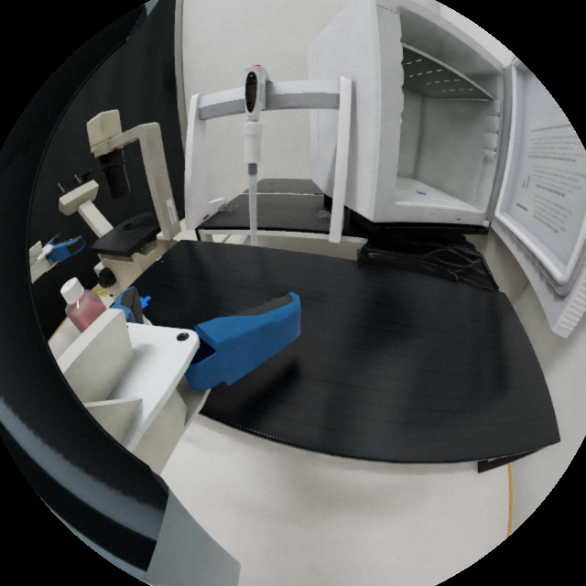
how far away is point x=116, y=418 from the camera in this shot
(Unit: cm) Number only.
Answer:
5.4
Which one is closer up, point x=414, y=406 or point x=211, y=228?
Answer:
point x=414, y=406
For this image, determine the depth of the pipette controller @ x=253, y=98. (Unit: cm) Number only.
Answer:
22.9
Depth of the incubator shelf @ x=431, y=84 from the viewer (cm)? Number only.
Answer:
25.1
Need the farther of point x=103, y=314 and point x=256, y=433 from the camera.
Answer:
point x=256, y=433
